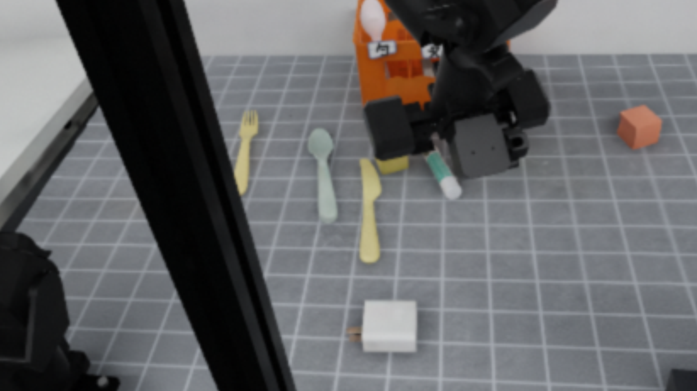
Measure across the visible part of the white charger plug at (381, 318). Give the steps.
Actual size ~ 4.8 cm
Edges: (381, 300), (381, 351)
Size in pixels = 351 - 300 = 51 px
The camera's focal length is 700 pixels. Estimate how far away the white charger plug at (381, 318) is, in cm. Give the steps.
Distance from the camera = focal length * actual size / size in pixels = 700 * 4.8 / 51 = 65.9 cm
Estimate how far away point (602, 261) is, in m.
0.721
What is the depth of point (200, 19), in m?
1.108
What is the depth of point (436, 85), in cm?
66.5
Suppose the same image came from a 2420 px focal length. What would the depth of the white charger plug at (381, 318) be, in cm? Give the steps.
Distance from the camera = focal length * actual size / size in pixels = 2420 * 4.8 / 51 = 227.8 cm
